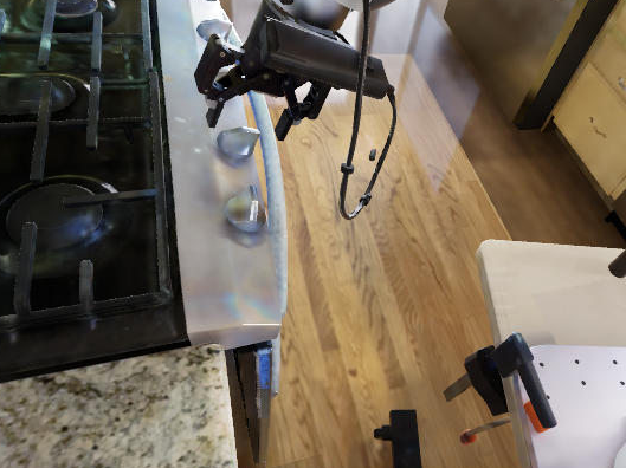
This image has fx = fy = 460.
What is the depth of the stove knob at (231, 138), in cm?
54.7
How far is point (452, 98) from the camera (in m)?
2.276
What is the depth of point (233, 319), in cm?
44.9
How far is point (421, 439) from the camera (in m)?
1.312
